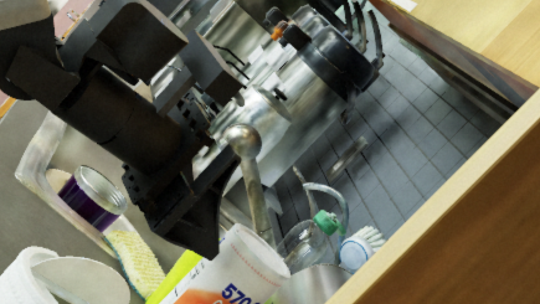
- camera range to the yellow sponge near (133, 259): 118.2 cm
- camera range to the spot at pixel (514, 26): 95.7 cm
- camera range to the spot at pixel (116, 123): 81.6 cm
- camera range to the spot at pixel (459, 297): 35.7 cm
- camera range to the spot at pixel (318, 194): 206.0 cm
